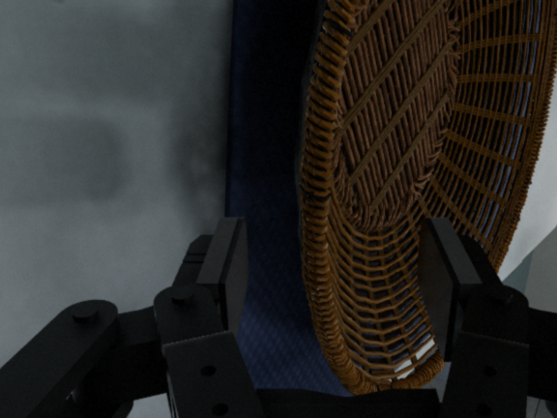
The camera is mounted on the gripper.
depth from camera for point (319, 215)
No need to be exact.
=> 7 inches
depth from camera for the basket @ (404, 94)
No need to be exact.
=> 12 inches
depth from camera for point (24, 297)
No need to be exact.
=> 6 inches
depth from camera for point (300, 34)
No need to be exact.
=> 9 inches
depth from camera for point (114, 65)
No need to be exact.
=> 7 inches
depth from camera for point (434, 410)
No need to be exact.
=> 4 inches
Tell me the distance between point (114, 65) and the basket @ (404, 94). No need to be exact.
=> 7 inches
